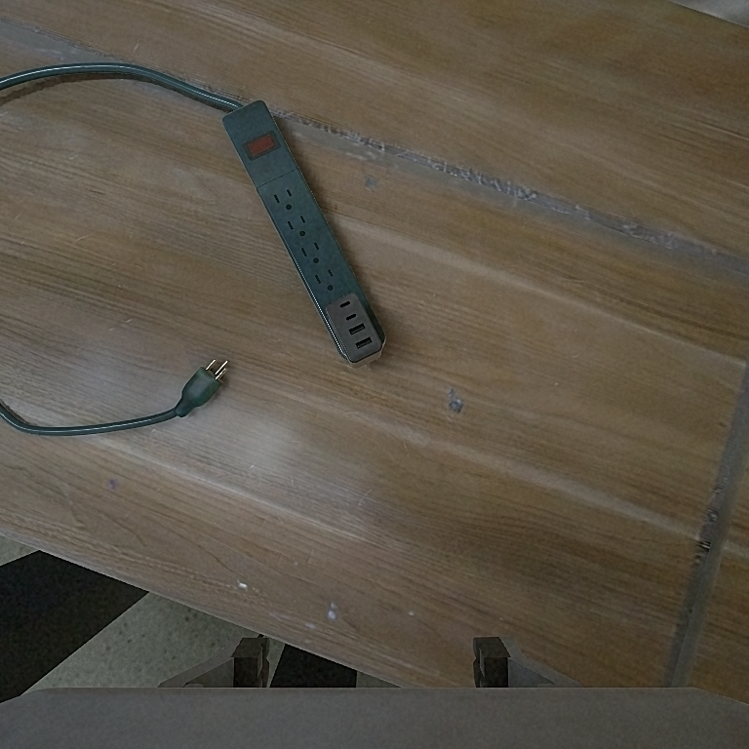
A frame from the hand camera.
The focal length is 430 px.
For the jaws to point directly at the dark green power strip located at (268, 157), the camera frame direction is up.
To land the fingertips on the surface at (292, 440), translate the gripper 7.7 centimetres to the left, 7.1 centimetres up and 23.7 centimetres forward.
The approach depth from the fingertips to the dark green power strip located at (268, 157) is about 20.1 centimetres.
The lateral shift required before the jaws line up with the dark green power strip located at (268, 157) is 9.7 centimetres to the left.
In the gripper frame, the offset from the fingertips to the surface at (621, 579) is 23.2 centimetres to the right, 5.8 centimetres down and 24.2 centimetres forward.
